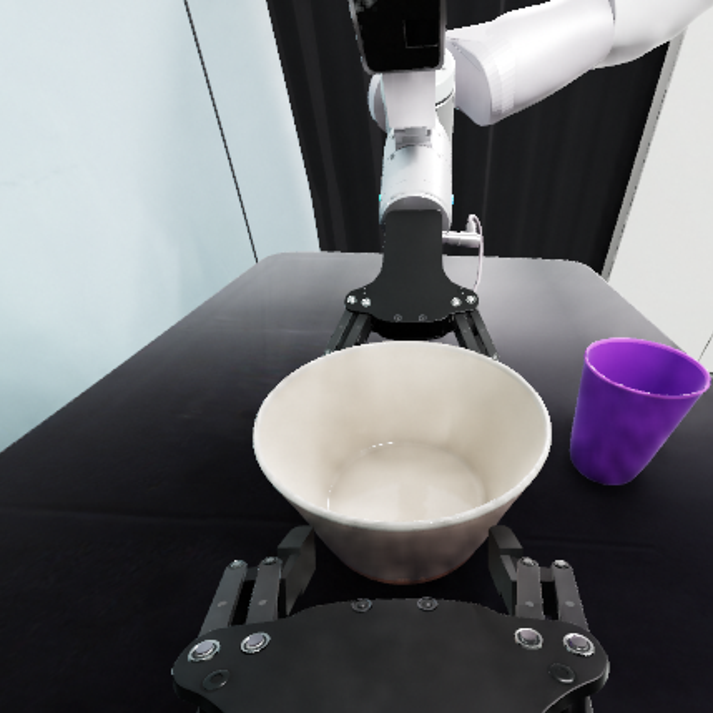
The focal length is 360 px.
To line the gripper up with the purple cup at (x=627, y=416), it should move 122 mm to the right and 48 mm up.
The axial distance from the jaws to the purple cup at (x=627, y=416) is 51 mm.
